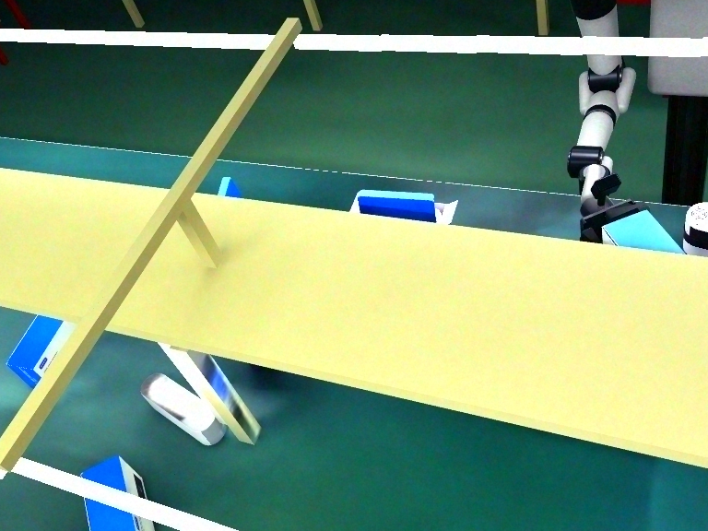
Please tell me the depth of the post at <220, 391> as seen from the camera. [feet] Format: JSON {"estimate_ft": 4.9}
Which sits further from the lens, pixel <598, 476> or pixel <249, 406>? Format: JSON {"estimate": "pixel <249, 406>"}
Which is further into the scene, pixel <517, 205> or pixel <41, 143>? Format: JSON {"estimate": "pixel <41, 143>"}
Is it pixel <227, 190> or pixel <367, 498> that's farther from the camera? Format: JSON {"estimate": "pixel <227, 190>"}
